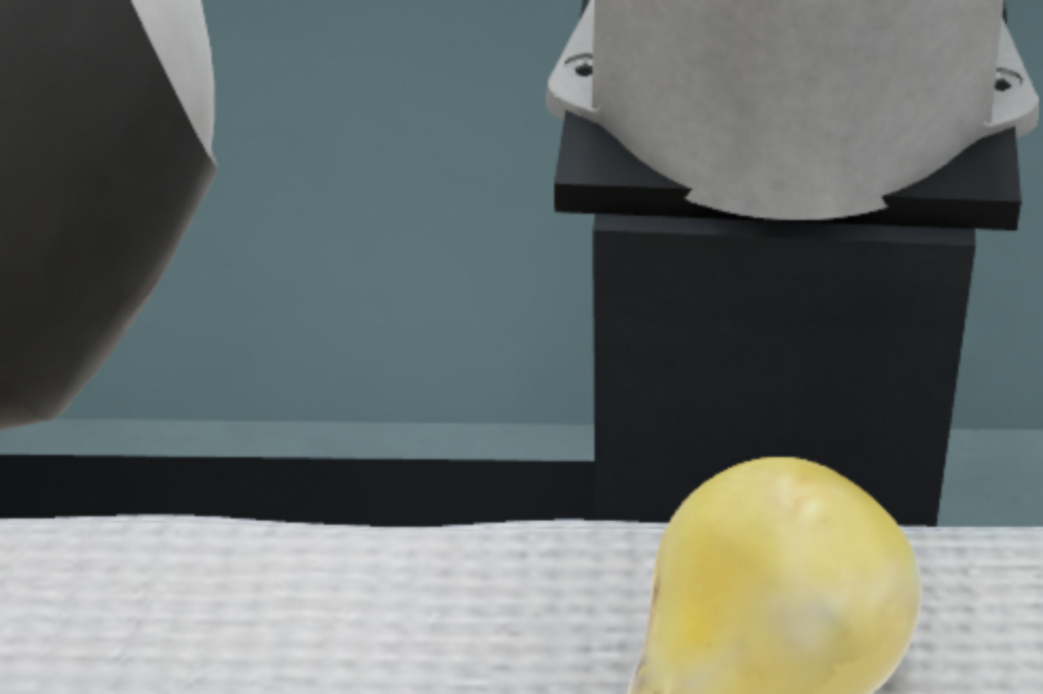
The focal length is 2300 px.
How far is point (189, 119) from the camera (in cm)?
25.9
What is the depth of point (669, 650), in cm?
64.4
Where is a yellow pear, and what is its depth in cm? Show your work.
Position in the image: (824, 572)
Edge pixels: (649, 601), (902, 654)
Span in pixels = sqrt((902 - 649)**2 + (654 - 601)**2) = 258 px
Real span ~ 7.3 cm
Distance = focal length * real span / span in pixels = 2300 * 7.3 / 258 = 65.1 cm
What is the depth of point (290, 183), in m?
2.098
